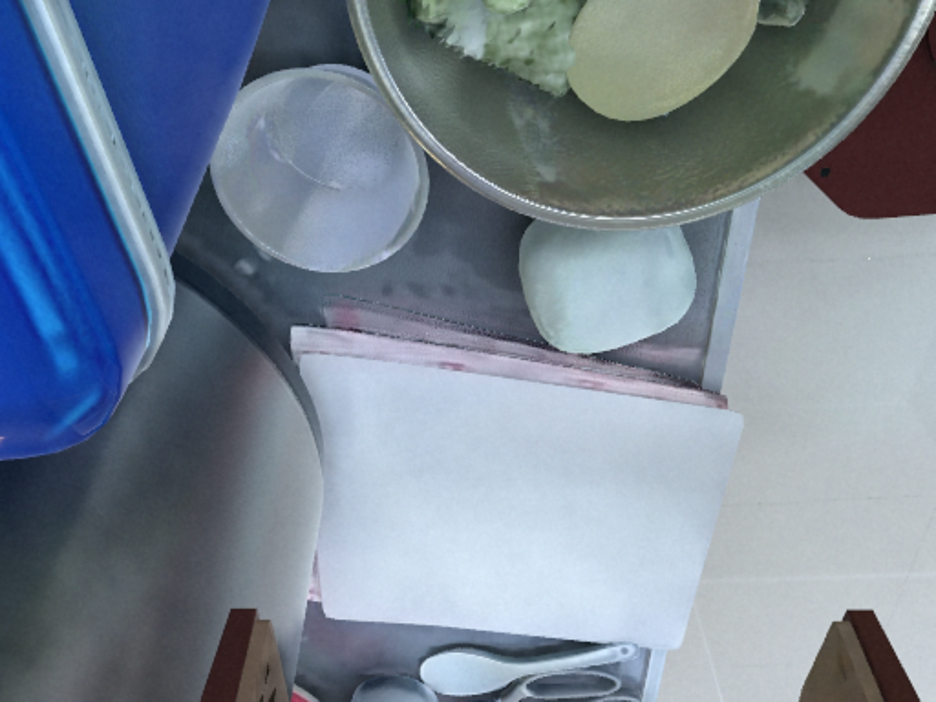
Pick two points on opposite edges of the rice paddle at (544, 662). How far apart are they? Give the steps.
Real span: about 18.4 cm
Endpoints: (420, 676), (639, 652)
Apparent span = sqrt((639 - 420)^2 + (676 - 652)^2) = 220 px
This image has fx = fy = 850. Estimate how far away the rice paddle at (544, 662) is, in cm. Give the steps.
Depth = focal length * real span / apparent span = 850 * 18.4 / 220 = 71.1 cm
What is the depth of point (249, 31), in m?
0.295
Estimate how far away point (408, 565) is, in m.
0.626
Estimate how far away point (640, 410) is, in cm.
51.5
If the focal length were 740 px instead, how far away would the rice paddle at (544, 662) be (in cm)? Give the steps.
Depth = focal length * real span / apparent span = 740 * 18.4 / 220 = 61.9 cm
